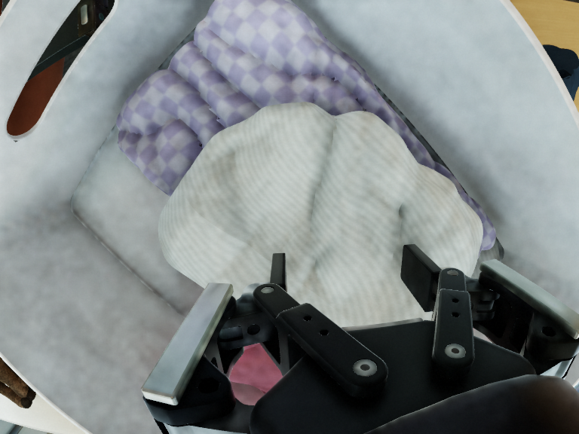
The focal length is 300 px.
[INFO] estimated depth of point (x=493, y=39): 0.09 m
[INFO] d(point (x=556, y=212), point (x=159, y=44)): 0.29 m
[INFO] point (x=508, y=110) z-depth: 0.11 m
[INFO] point (x=159, y=44) z distance from camera: 0.18 m
[INFO] less depth (point (x=448, y=38) vs point (x=556, y=212)): point (x=448, y=38)
[INFO] straight-line distance point (x=493, y=39) to point (x=508, y=110): 0.04 m
